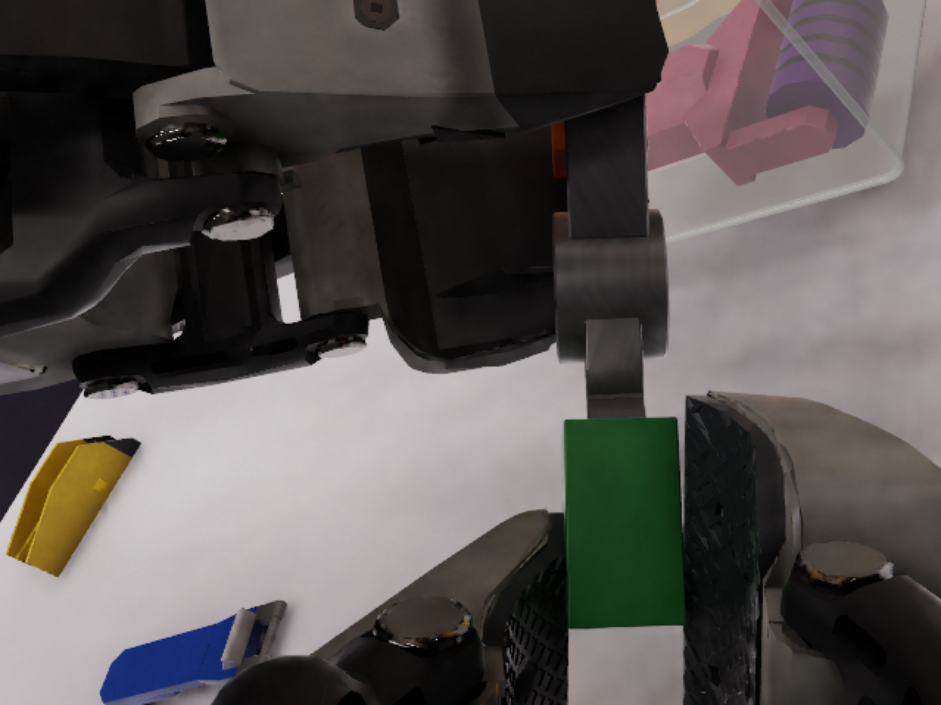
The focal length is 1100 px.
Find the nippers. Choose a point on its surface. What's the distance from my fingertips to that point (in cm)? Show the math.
Where the fingertips would meet: at (623, 554), depth: about 14.4 cm
Nippers: at (632, 295), depth: about 13.4 cm
Ahead = object depth - fingertip depth = 13.4 - 14.4 = -1.0 cm
Right of the fingertips: about 0.1 cm
Down from the fingertips: about -3.4 cm
Total distance = sqrt(ahead^2 + right^2 + down^2) = sqrt((-1.0)^2 + 0.1^2 + (-3.4)^2) = 3.5 cm
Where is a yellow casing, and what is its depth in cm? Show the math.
Pixel: (97, 465)
Edges: (23, 563), (102, 435)
Span in pixels = sqrt((102 - 23)^2 + (563 - 435)^2) = 150 px
True span: about 6.8 cm
Distance from the camera = focal length * true span / span in pixels = 1100 * 6.8 / 150 = 49.9 cm
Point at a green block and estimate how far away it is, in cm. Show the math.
Pixel: (628, 582)
Edges: (618, 418), (627, 626)
Span in pixels = sqrt((627 - 618)^2 + (626 - 418)^2) = 208 px
True span: about 2.2 cm
Distance from the camera = focal length * true span / span in pixels = 1100 * 2.2 / 208 = 11.6 cm
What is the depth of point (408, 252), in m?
0.17
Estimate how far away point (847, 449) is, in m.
0.10
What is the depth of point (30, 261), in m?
0.11
